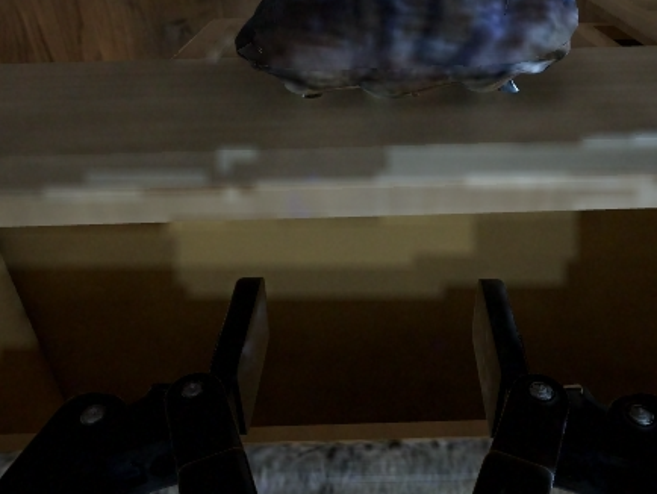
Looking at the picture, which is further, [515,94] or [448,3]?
[515,94]

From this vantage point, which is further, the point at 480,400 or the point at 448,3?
the point at 480,400

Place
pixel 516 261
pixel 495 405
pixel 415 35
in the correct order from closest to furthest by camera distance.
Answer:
pixel 495 405
pixel 415 35
pixel 516 261

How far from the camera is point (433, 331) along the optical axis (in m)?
0.345

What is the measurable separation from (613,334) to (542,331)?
4.3 centimetres

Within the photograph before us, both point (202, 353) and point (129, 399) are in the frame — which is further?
point (129, 399)

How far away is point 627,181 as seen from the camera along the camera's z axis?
17.2cm

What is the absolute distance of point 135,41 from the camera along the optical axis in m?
1.005

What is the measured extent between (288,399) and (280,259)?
0.351 ft

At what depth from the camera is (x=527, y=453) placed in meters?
0.106

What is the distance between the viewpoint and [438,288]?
0.328 m

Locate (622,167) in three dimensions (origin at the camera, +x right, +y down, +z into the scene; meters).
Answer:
(0.090, -0.024, 0.173)

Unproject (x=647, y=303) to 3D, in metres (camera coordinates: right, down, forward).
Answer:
(0.184, 0.033, 0.326)

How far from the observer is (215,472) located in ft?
0.337

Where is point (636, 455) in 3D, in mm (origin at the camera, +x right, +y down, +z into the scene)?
(58, 39, 107)

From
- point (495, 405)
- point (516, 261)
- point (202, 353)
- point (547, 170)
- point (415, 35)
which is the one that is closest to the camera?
point (495, 405)

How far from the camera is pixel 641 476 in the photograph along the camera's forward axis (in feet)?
0.367

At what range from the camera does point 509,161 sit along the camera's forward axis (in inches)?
7.01

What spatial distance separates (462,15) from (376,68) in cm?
3.4

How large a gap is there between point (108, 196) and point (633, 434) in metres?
0.156

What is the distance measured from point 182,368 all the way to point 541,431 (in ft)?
0.964

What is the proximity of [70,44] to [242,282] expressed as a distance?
100.8cm

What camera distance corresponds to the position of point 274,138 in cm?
19.3
